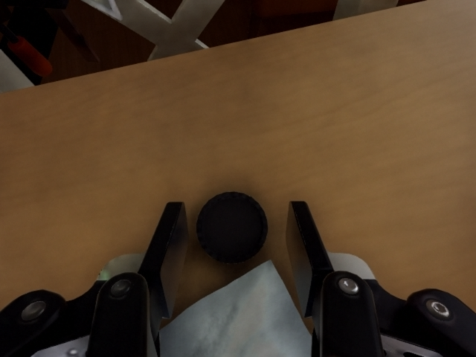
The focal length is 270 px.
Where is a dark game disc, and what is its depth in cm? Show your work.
Position in the image: (226, 236)
Endpoints: (232, 191), (232, 264)
Span in the image = 264 − 191 = 73 px
Real span ≈ 3.3 cm
Distance from the camera = focal length × real span / span in the image = 270 × 3.3 / 73 = 12.2 cm
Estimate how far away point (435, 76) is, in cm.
15.1
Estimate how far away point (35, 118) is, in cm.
14.7
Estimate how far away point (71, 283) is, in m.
0.121
